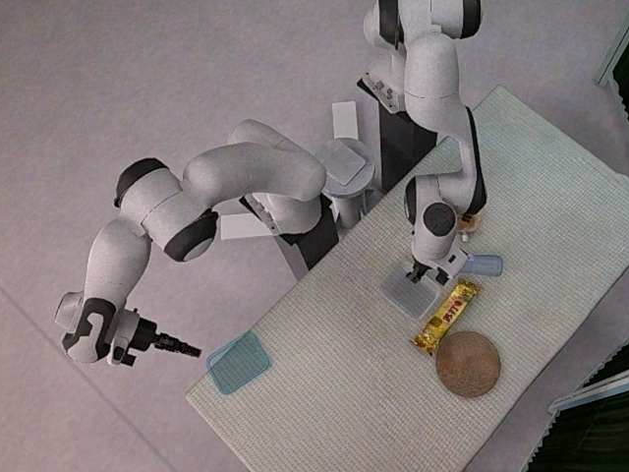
The real width of the brown round coaster is about 0.16 meters.
Width-wise, the translucent blue rounded rectangle comes in at 0.14 meters.
The camera sees the brown round coaster at a depth of 1.65 meters.
